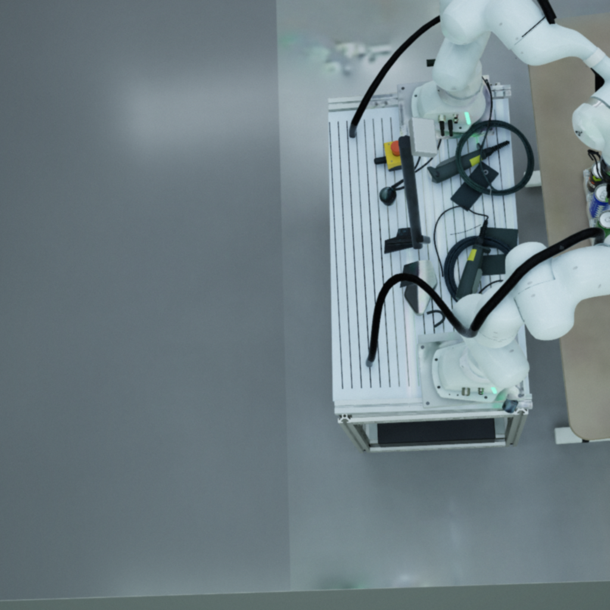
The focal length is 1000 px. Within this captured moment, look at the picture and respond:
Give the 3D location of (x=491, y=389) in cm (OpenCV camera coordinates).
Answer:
(50.9, 23.0, 272.7)

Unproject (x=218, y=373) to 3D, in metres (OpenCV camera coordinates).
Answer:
(-0.323, 0.258, 3.748)

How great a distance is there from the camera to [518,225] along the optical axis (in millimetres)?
3733

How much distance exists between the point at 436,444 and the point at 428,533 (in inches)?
13.06

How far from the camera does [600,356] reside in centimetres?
266.3

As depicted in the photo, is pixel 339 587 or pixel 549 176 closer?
pixel 549 176

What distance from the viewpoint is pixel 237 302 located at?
381.6 cm

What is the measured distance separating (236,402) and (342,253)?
93.4 centimetres

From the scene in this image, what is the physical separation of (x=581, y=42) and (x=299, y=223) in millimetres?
1711

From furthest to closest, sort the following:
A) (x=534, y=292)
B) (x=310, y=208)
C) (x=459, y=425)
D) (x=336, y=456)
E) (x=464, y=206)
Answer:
1. (x=310, y=208)
2. (x=336, y=456)
3. (x=459, y=425)
4. (x=464, y=206)
5. (x=534, y=292)

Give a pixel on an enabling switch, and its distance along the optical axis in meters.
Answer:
(470, 273), 2.888 meters

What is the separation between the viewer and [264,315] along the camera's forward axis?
12.420 feet

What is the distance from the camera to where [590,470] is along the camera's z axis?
135.82 inches

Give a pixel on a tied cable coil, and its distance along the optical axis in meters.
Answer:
(460, 245), 2.953 meters

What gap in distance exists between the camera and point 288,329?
12.323ft

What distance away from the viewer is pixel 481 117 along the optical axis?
304.8 centimetres

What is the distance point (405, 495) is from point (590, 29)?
1664mm

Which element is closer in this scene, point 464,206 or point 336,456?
point 464,206

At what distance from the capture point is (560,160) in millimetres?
2832
